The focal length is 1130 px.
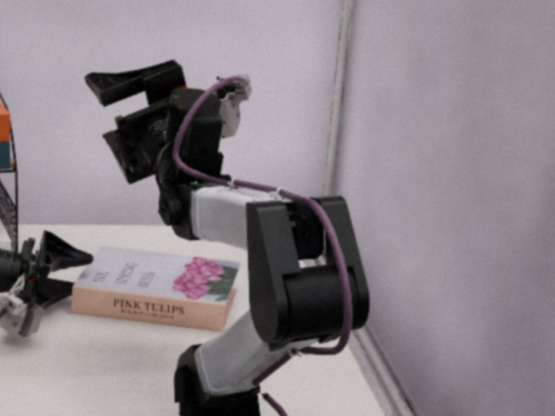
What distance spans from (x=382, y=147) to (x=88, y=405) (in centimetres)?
62.3

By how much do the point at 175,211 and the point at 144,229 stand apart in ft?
2.44

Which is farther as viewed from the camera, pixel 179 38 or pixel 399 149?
pixel 179 38

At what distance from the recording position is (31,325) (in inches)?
58.17

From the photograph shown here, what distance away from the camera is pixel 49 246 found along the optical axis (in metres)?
1.58

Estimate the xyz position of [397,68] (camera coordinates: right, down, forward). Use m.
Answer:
(0.175, -0.204, 1.653)

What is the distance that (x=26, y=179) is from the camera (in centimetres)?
193.5

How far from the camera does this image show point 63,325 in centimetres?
156.9

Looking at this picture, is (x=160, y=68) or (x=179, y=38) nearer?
(x=160, y=68)

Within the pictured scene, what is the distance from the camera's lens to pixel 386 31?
5.609 feet

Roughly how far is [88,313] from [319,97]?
0.62 m

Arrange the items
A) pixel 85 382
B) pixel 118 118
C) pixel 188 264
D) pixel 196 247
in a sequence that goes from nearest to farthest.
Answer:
pixel 118 118 < pixel 85 382 < pixel 188 264 < pixel 196 247

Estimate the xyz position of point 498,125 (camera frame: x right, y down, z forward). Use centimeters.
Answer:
(25.0, -9.4, 127.9)

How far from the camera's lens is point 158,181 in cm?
121.6

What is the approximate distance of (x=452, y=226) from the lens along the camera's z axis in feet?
4.67

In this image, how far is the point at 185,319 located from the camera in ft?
5.20

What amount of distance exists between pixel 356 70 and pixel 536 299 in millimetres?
782

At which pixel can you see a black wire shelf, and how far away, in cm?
(15,236), 172.1 cm
